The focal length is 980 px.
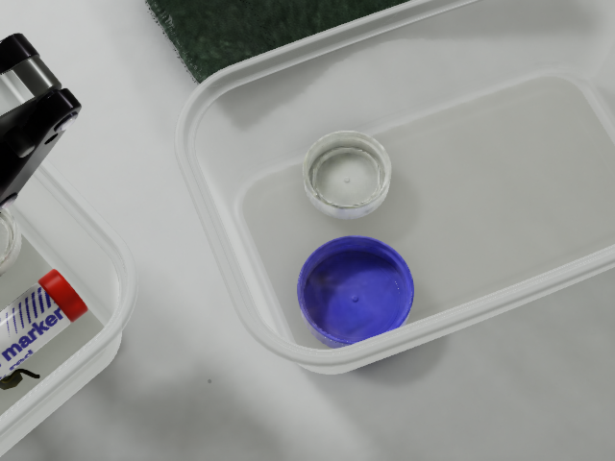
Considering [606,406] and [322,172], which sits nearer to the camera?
[606,406]

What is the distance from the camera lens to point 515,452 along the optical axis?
0.325 metres

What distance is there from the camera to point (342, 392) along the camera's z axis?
335mm

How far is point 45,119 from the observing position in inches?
9.95

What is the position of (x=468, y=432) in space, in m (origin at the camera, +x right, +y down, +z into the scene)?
(0.054, 0.067, 0.328)

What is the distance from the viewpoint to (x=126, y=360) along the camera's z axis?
1.122 ft

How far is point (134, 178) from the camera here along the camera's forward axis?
372 mm

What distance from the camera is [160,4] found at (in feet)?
1.277

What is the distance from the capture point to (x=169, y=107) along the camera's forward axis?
0.385 metres

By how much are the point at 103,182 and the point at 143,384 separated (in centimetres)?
8.1

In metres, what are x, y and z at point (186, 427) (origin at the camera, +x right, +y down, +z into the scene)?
(-0.041, 0.066, 0.331)

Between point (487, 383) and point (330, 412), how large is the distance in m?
0.055

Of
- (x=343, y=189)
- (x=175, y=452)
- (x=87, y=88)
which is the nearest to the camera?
(x=175, y=452)

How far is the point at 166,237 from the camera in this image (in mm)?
361

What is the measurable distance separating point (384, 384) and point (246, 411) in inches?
1.89

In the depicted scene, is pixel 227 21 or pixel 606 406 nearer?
pixel 606 406

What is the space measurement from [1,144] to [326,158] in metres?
0.134
